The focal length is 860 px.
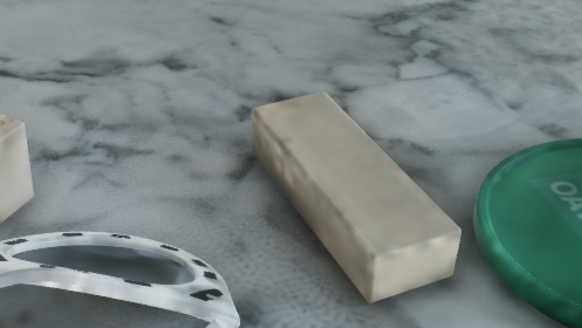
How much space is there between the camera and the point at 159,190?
0.248 meters

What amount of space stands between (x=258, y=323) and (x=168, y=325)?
2.1 cm

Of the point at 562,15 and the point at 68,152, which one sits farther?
the point at 562,15

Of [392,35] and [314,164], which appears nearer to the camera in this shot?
[314,164]

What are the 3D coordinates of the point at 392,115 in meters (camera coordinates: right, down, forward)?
(0.033, -0.016, 0.286)

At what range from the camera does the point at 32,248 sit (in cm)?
20.1

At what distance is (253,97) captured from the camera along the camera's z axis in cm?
29.4

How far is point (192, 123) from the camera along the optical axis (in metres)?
0.279

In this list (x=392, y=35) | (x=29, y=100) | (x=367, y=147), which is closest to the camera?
(x=367, y=147)

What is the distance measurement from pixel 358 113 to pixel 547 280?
95 millimetres

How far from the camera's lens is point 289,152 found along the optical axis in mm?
237

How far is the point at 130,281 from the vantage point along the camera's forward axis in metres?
0.181

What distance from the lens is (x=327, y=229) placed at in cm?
22.4

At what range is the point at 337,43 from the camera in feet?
1.079

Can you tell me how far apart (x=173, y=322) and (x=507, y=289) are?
83 millimetres

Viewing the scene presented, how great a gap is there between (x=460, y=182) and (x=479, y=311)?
0.054 m

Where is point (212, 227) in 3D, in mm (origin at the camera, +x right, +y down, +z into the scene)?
(-21, 17, 235)

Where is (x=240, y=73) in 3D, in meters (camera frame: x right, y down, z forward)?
(-0.018, -0.032, 0.308)

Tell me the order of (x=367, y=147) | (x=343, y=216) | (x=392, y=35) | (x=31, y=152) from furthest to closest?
1. (x=392, y=35)
2. (x=31, y=152)
3. (x=367, y=147)
4. (x=343, y=216)

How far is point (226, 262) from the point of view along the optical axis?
0.731 ft

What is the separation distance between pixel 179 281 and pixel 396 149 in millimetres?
98

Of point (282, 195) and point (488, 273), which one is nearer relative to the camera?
point (488, 273)

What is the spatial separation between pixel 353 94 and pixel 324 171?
0.239 ft
